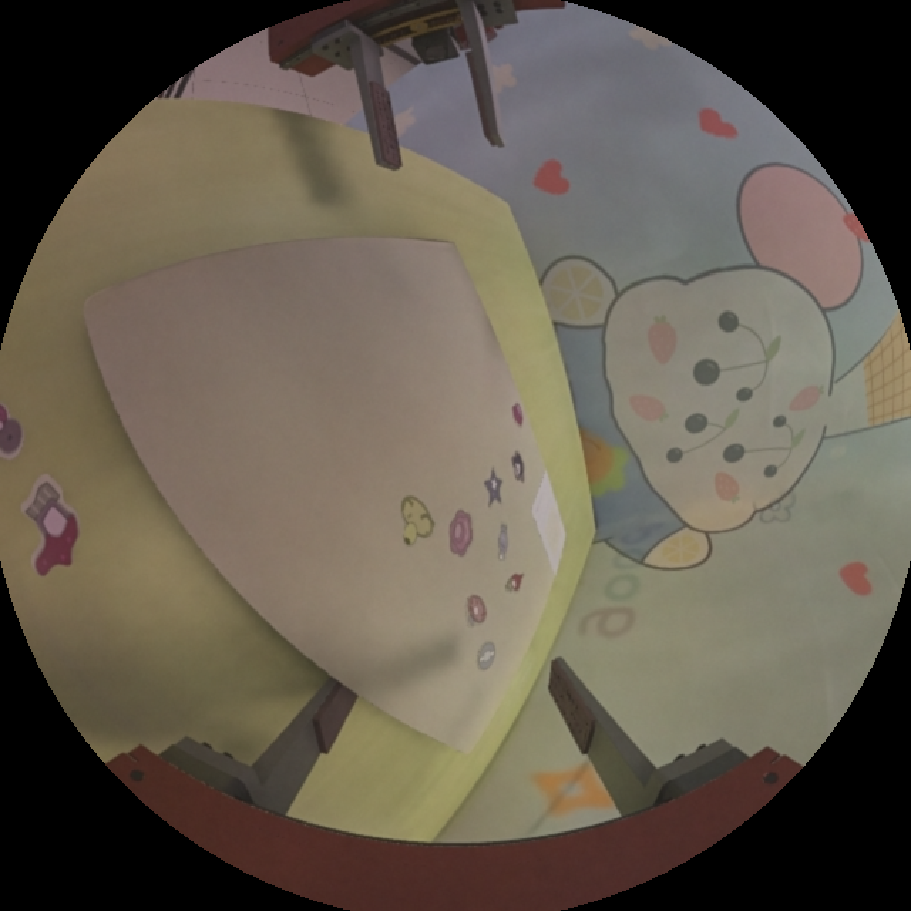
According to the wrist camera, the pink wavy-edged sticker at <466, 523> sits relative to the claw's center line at 7.8 cm up.
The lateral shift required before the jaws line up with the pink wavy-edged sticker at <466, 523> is 0.7 cm right.
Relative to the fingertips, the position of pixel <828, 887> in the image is lower.
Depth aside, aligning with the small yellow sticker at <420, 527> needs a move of 1.6 cm left and 7.8 cm up.
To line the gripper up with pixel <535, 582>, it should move 7.0 cm right and 1.9 cm up.
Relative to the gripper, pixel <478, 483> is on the right.
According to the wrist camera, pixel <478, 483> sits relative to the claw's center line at 10.2 cm up.
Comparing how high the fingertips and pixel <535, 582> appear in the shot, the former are lower.
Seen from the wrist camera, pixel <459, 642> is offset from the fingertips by 0.3 cm right.
